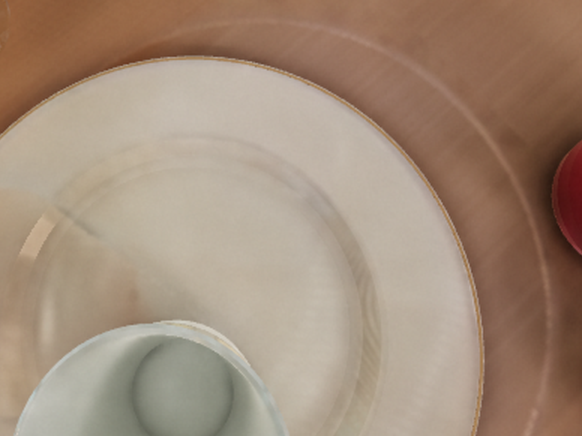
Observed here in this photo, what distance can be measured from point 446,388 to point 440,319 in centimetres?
2.9

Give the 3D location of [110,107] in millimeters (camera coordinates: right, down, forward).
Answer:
(-94, -57, 202)

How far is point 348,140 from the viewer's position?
217 millimetres

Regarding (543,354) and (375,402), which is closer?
(375,402)

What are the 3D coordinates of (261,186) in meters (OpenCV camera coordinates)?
(-0.018, -0.017, 0.221)

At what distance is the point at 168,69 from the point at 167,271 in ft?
0.339

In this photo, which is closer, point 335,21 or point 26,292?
point 26,292

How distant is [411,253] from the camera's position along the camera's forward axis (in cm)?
21.9

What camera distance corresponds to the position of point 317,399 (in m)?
0.219

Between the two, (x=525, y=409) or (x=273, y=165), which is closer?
(x=273, y=165)

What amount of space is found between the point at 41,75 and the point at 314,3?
161 millimetres

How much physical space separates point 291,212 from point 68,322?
0.125m

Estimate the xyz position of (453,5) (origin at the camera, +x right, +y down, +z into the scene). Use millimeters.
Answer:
(88, -121, 249)

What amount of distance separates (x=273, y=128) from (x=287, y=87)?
0.85 inches

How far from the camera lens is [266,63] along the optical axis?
0.233 m

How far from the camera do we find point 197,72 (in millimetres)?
208

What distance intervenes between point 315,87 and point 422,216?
0.080 meters

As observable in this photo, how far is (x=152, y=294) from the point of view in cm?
21.0

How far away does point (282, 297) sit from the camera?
0.219 meters

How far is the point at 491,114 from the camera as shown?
248mm

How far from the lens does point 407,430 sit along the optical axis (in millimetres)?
214
